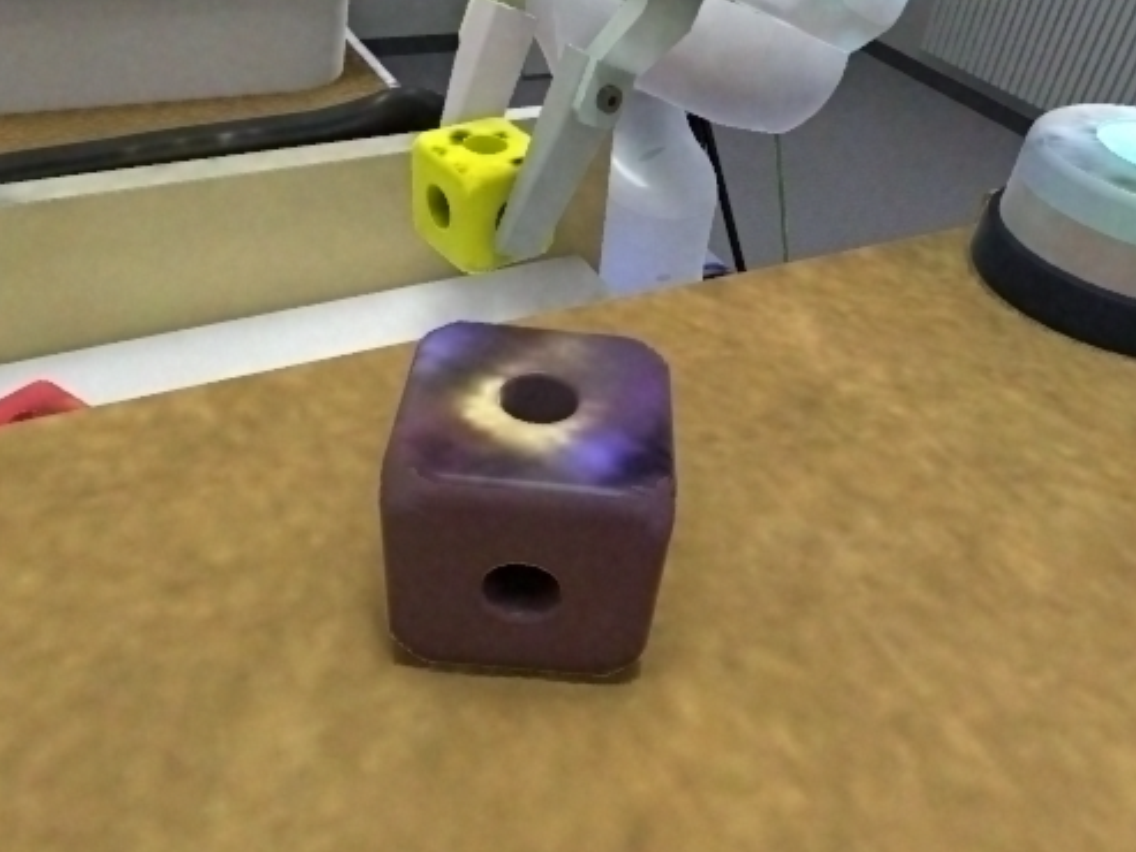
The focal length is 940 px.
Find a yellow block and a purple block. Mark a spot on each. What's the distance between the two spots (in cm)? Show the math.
Yellow block: pixel (464, 233), depth ≈ 29.6 cm
Purple block: pixel (551, 539), depth ≈ 11.2 cm
Difference in the image plane ≈ 8.5 cm
Depth difference = 29.6 - 11.2 = 18.4 cm
Straight-line distance = sqrt(difference in the image plane^2 + depth difference^2) = sqrt(8.5^2 + 18.4^2) = 20.3 cm
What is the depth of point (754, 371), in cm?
19.3
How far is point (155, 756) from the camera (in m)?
0.117
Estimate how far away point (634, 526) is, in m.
0.110
